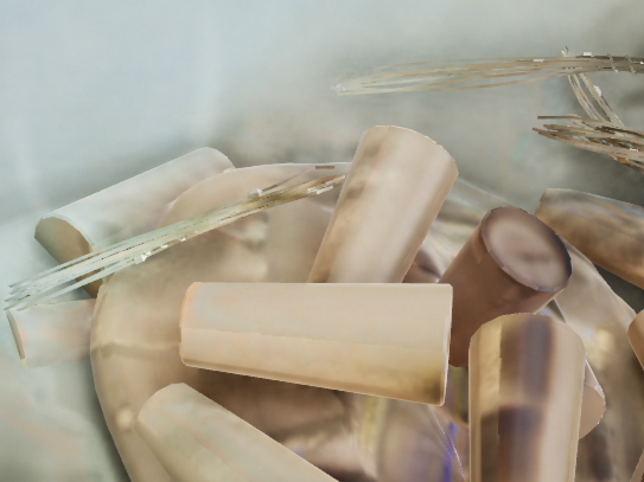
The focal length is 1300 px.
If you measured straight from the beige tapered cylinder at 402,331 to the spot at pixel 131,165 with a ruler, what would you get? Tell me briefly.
~3.9 in
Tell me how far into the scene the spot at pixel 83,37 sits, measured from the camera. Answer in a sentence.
The spot at pixel 83,37 sits about 11.3 in away.
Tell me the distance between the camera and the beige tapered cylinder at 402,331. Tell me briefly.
8.8 in.
